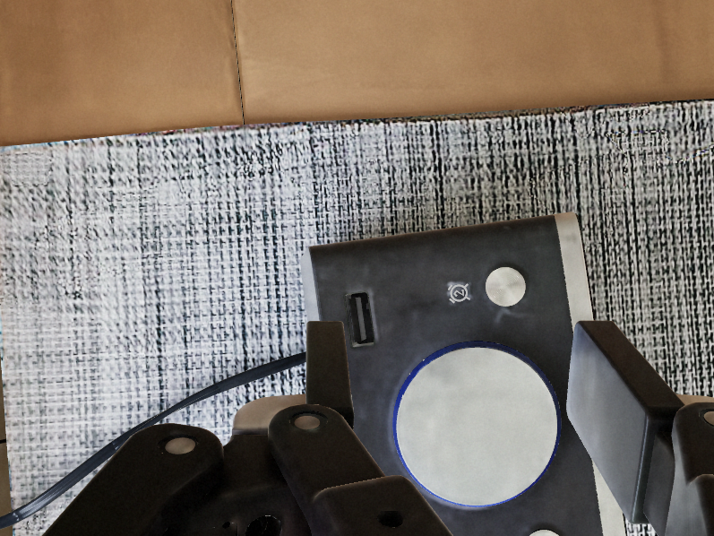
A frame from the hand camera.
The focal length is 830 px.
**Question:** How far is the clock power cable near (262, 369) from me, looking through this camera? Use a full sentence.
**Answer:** From the look of it, the clock power cable near (262, 369) is 26.2 centimeters from the camera.

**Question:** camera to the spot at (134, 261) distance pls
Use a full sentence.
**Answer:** The estimated depth of the spot at (134, 261) from the camera is 26.4 centimeters.

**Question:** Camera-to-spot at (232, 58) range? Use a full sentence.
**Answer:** Looking through the camera, the spot at (232, 58) is about 27.2 centimeters away.

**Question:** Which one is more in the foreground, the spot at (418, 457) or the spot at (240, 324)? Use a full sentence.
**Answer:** From the camera's viewpoint, the closer of the spot at (418, 457) and the spot at (240, 324) is the spot at (418, 457).

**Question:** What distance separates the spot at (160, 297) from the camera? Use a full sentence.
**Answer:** The scene depth at the spot at (160, 297) is 26.4 centimeters.

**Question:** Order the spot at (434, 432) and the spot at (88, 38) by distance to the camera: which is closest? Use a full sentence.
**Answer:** Of the spot at (434, 432) and the spot at (88, 38), the lower depth value goes to the spot at (434, 432).

